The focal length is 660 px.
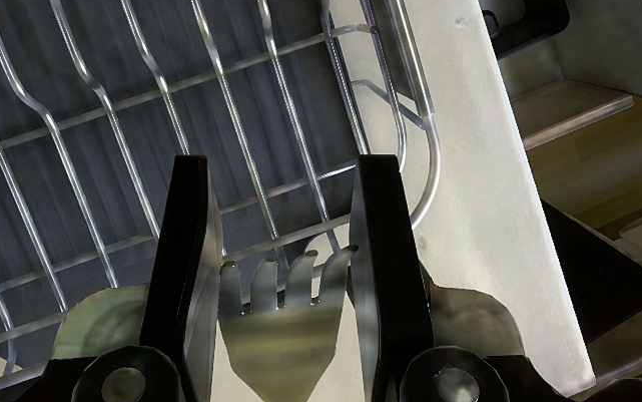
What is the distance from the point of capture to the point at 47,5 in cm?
33.2

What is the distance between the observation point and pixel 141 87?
1.178 feet

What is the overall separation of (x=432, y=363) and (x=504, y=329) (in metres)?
0.016

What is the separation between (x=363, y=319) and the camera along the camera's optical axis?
0.104 m

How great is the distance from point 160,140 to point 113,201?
0.148 ft

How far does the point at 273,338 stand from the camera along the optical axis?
0.482 feet

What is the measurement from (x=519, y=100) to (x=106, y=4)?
1.376 feet

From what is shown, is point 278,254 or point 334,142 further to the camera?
point 334,142

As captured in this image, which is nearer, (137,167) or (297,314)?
(297,314)

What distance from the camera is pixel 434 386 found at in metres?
0.078

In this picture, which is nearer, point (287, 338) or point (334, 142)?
point (287, 338)

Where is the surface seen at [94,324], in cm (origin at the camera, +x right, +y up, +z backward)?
(-3.0, -1.6, -8.8)

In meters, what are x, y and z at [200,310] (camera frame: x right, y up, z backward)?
(-0.017, -0.016, -0.096)

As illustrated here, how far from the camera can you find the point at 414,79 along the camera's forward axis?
0.930 ft

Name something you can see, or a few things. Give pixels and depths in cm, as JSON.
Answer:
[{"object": "fork", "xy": [269, 332], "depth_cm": 14.5}]

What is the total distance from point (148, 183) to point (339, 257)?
285mm

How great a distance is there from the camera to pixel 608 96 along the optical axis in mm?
558

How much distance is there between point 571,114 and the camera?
55.1cm
